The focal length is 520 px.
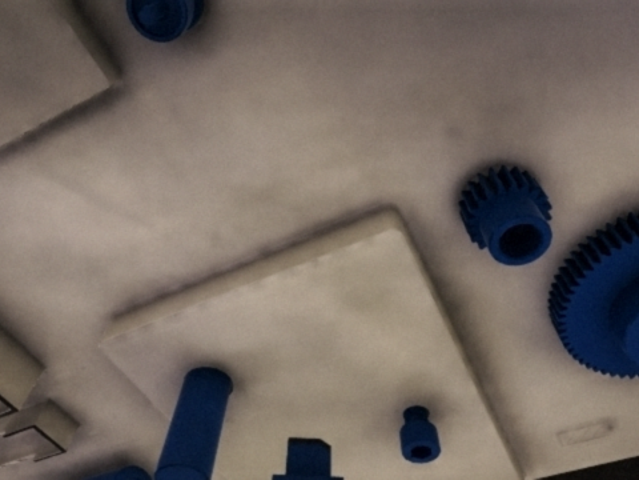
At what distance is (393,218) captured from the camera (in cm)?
14.6

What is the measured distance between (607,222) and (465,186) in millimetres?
44

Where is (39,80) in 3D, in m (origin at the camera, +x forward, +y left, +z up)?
(0.125, 0.068, 0.039)

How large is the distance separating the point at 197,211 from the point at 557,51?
105 millimetres

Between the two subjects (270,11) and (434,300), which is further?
(434,300)

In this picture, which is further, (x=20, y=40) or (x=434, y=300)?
(x=434, y=300)

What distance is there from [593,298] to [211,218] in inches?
4.60

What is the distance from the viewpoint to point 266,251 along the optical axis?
16.2 cm

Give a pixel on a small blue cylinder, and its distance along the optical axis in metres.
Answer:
[417,447], 0.175 metres

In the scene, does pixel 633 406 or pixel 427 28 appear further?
pixel 633 406

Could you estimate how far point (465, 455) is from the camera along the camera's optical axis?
19.4 cm

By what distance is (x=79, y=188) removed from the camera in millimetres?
151

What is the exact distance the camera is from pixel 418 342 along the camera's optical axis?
16.3 cm

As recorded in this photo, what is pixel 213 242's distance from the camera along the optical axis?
6.32 inches

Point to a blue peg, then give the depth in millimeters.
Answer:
(189,418), 156 millimeters

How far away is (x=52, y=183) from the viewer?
0.151 metres

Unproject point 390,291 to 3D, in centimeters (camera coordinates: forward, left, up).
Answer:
(15.2, -2.1, -1.5)

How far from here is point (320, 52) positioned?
12.8 cm

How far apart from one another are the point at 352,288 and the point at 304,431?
6.8 centimetres
